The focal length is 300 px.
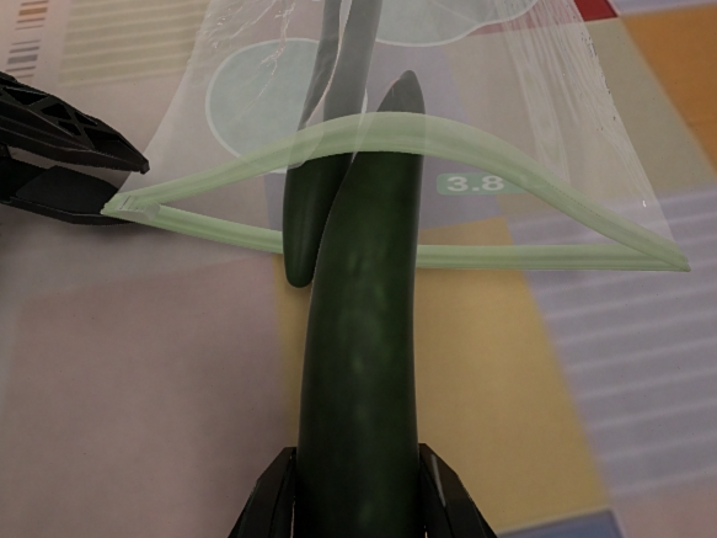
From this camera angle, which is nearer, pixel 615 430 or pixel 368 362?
pixel 368 362

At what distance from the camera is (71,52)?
7.84 inches

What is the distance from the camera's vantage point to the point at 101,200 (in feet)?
0.479

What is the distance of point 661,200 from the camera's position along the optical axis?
193 millimetres

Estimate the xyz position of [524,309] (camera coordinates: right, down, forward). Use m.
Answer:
(0.089, 0.020, 0.174)

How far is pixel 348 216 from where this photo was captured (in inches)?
4.64

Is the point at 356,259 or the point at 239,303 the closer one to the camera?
the point at 356,259

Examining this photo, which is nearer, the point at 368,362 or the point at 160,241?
the point at 368,362

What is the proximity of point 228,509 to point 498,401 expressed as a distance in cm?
13.7

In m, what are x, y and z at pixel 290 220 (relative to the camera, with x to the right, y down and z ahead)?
(-0.032, -0.023, 0.137)

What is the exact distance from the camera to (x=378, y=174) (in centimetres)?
12.4

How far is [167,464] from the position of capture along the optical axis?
15.0cm

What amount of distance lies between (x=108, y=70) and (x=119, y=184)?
97mm

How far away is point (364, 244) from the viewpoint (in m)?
0.111

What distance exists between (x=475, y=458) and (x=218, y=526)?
0.398 feet

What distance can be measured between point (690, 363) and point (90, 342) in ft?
1.029

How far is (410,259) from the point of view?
119mm

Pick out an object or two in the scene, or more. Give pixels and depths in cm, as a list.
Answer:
- clear zipper bag [370, 16]: 10.0 cm
- green cucumber [367, 251]: 11.0 cm
